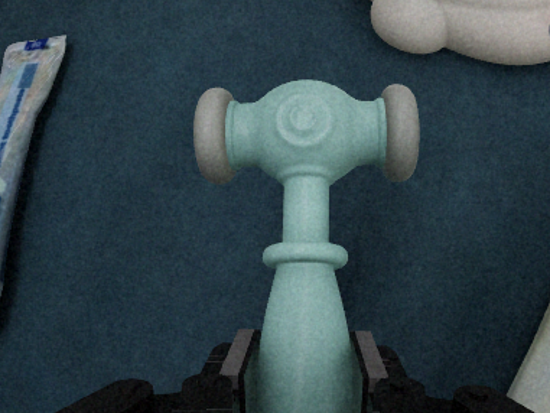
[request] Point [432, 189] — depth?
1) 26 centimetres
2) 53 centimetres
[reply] 1) 26 centimetres
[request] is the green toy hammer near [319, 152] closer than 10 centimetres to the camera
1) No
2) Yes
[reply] 1) No
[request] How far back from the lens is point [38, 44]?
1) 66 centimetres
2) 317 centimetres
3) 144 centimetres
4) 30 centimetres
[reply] 4) 30 centimetres
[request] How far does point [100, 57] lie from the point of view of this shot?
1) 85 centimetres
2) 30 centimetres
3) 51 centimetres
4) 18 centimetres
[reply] 2) 30 centimetres
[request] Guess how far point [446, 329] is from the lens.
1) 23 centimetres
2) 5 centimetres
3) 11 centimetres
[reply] 1) 23 centimetres
